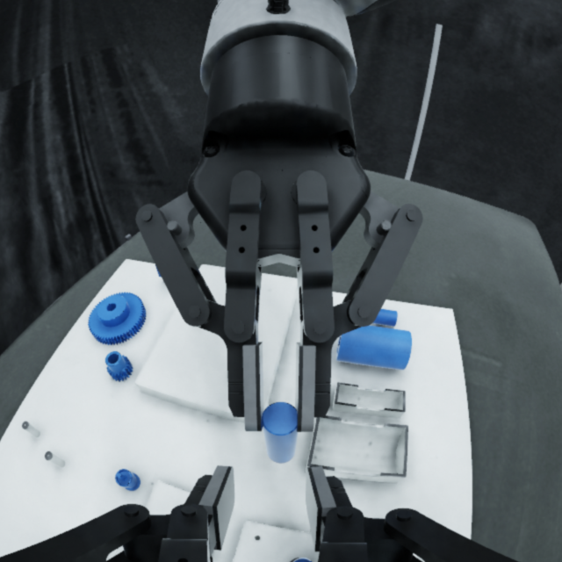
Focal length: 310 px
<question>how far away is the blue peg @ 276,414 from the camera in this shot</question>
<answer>12.5 centimeters.</answer>
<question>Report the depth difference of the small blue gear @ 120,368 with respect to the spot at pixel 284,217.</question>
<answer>Roughly 10.4 centimeters farther from the camera.</answer>
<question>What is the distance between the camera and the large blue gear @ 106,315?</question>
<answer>Its depth is about 26.5 centimeters.</answer>
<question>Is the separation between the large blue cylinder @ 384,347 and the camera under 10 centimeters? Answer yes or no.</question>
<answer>no</answer>
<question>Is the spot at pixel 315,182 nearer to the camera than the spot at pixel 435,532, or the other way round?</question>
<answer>The closer one is the spot at pixel 435,532.</answer>
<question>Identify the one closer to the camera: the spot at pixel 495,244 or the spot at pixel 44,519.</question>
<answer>The spot at pixel 44,519 is in front.</answer>
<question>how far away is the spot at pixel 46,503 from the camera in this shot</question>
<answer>About 14.8 centimeters.</answer>
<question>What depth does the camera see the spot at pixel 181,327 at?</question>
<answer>Estimated at 26.6 centimeters.</answer>
